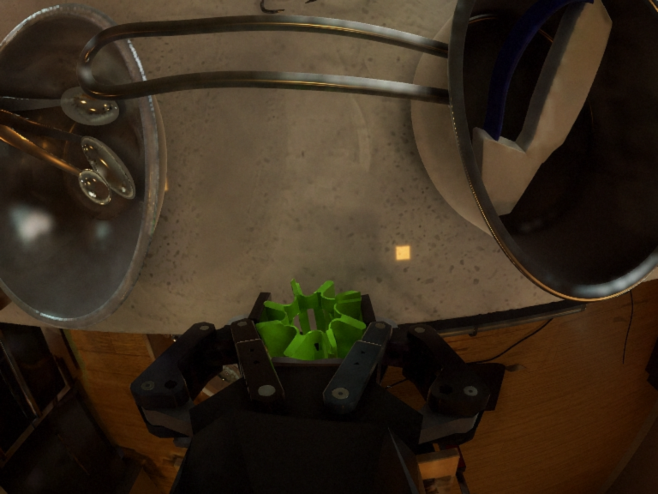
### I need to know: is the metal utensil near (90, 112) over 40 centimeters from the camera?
no

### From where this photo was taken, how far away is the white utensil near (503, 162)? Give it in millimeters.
It's roughly 163 millimeters from the lens.

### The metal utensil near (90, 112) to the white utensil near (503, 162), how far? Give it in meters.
They're about 0.271 meters apart.

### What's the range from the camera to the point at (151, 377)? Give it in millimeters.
It's about 110 millimeters away.

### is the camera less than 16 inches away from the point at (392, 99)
yes

